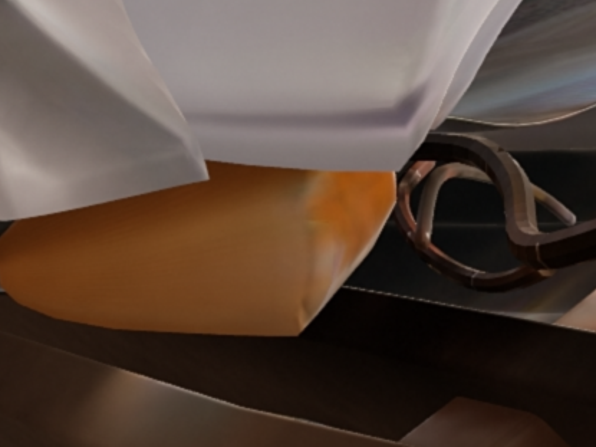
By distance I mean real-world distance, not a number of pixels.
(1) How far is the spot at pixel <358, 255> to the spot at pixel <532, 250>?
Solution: The estimated distance from the spot at pixel <532, 250> to the spot at pixel <358, 255> is 1.3 inches.
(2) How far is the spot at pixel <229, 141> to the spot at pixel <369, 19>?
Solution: The estimated distance from the spot at pixel <369, 19> to the spot at pixel <229, 141> is 1.9 inches.
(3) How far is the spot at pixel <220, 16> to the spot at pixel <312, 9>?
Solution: The estimated distance from the spot at pixel <312, 9> to the spot at pixel <220, 16> is 0.8 inches.
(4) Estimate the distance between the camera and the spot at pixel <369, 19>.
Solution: The distance between the lens and the spot at pixel <369, 19> is 10.3 inches.
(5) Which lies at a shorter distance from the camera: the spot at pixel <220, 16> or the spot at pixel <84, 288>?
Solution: Of the spot at pixel <220, 16> and the spot at pixel <84, 288>, the shallower in depth is the spot at pixel <220, 16>.
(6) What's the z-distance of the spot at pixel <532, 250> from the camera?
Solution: In this image, the depth of the spot at pixel <532, 250> is roughly 11.9 inches.
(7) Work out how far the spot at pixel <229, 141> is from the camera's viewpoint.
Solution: The distance from the camera to the spot at pixel <229, 141> is 11.8 inches.
